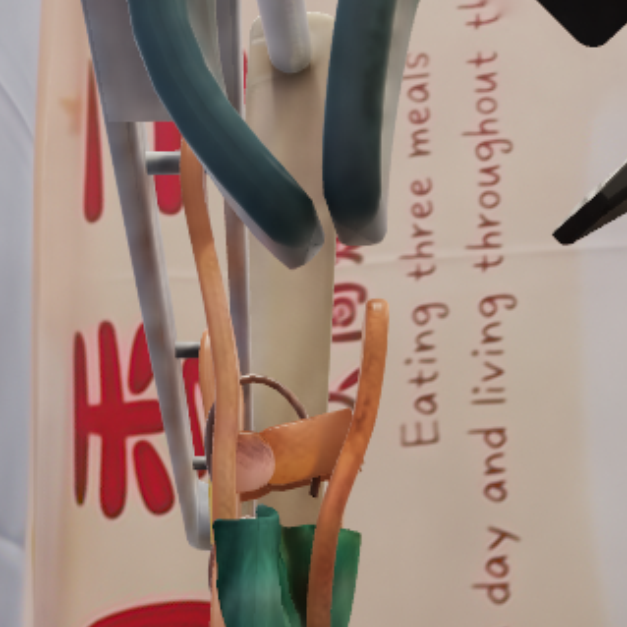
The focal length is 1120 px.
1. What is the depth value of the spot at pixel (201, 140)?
approximately 2.4 in
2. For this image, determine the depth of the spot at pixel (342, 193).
approximately 2.4 in
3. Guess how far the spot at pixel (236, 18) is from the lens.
approximately 5.0 in
